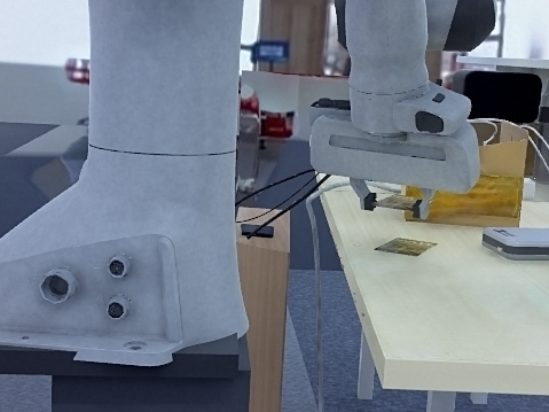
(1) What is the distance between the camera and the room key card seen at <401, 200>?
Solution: 1085 mm
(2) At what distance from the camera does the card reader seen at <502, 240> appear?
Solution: 1032 mm
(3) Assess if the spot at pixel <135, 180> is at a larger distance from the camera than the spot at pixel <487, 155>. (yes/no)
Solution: No
